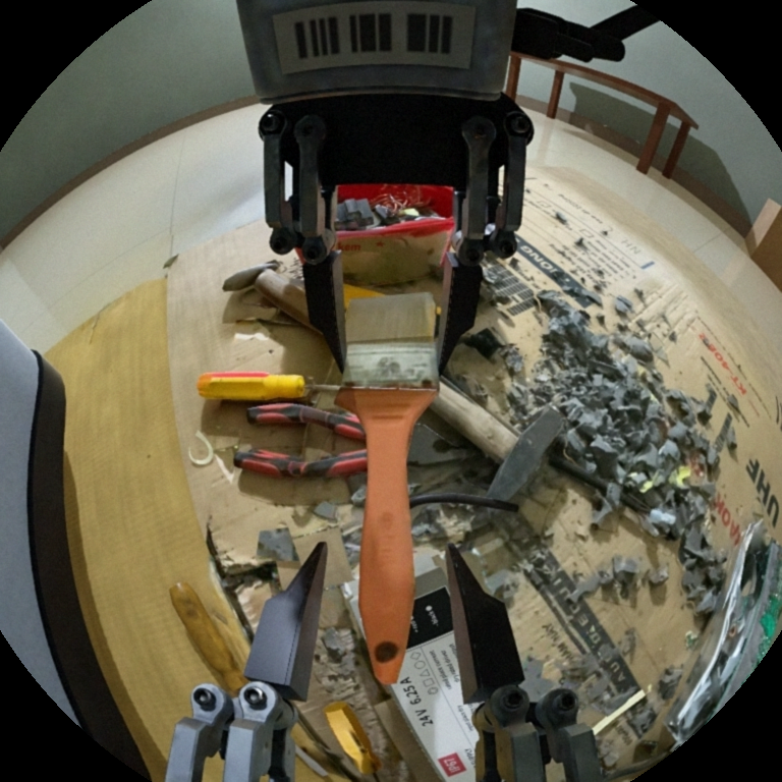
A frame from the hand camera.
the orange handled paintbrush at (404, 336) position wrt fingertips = 0 inches to the right, 2 inches up and 3 inches forward
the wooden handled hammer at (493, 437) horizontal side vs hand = right
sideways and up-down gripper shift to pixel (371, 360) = 0 inches to the left and 2 inches up
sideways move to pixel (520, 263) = 7 inches to the right
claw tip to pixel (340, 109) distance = 6 inches
